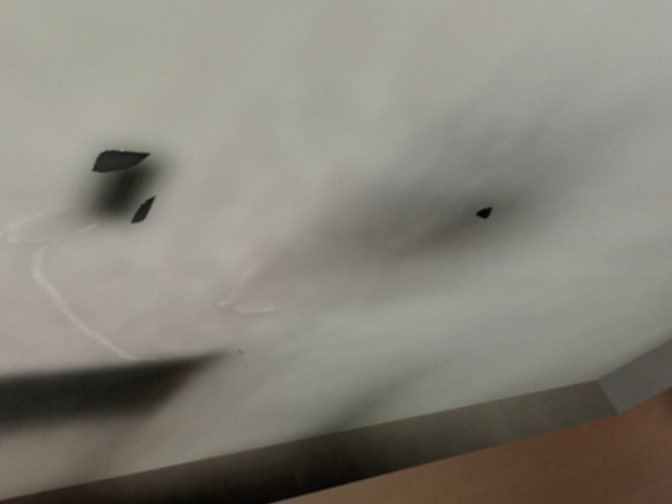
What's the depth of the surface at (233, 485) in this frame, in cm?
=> 186
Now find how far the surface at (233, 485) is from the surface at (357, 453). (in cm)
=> 50
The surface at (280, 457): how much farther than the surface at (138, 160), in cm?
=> 134
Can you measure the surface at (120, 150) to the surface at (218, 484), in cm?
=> 144
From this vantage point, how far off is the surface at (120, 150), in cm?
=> 65
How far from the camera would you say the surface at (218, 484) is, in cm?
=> 184
